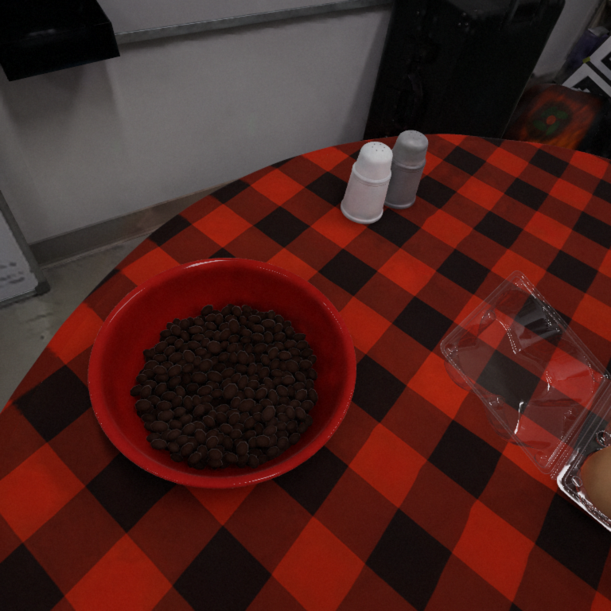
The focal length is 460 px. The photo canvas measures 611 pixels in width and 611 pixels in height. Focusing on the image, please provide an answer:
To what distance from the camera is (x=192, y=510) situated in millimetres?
283

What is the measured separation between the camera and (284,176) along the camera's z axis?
0.489 meters

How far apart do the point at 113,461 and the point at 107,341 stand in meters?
0.078

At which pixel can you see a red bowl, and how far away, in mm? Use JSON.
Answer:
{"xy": [198, 289], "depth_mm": 341}

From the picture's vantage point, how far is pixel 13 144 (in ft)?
3.363

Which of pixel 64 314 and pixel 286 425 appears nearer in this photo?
pixel 286 425

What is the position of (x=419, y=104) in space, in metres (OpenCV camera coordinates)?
(0.330, -0.580, 1.330)

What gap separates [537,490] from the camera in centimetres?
31.4

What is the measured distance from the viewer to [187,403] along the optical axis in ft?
1.001

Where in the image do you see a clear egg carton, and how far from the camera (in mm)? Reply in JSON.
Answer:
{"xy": [543, 370], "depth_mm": 368}

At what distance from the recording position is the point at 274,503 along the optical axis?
29.1 centimetres

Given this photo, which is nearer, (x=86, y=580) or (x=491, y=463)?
(x=86, y=580)

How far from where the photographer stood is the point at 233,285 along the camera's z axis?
0.346m

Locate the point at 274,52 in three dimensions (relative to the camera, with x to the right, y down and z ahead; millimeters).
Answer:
(-82, -676, 1228)

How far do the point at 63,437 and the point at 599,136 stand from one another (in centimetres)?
196.8

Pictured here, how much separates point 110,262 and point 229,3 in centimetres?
74.2

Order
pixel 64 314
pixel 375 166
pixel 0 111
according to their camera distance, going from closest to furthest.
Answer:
pixel 375 166
pixel 0 111
pixel 64 314

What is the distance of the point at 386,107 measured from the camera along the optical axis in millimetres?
1485

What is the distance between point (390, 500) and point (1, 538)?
23.1 cm
